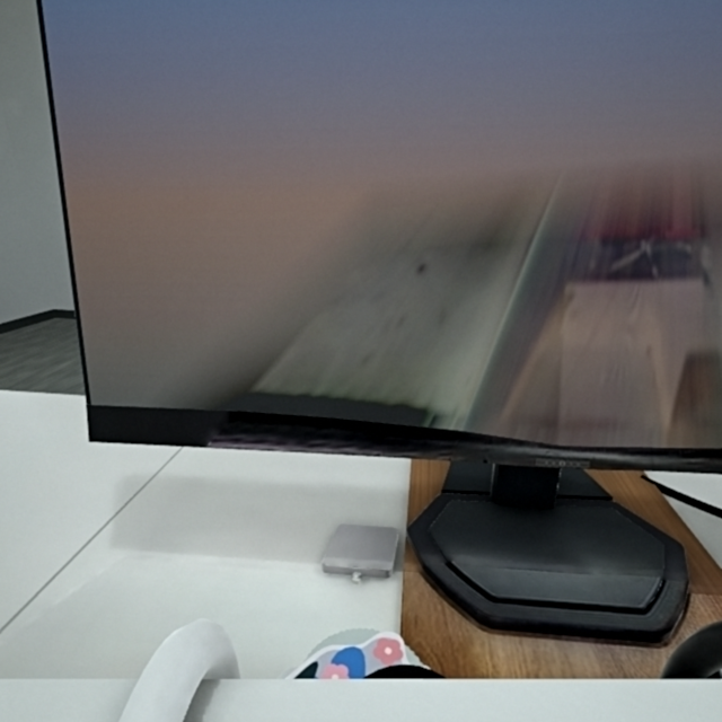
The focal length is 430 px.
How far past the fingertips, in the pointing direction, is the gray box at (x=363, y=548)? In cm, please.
22.1 centimetres ahead.
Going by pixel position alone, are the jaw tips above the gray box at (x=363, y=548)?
No.
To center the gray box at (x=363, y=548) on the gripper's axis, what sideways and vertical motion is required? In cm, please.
Move the gripper 0.4 centimetres to the right and 14.1 centimetres down.
